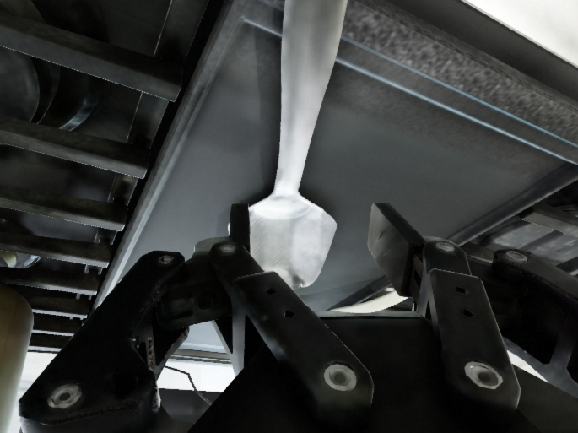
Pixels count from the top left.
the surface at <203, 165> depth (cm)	21.3
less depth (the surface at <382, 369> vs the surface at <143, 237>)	surface at <382, 369>
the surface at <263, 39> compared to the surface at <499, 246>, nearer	surface at <263, 39>
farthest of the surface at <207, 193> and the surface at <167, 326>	surface at <207, 193>
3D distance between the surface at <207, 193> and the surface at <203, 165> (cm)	2.7
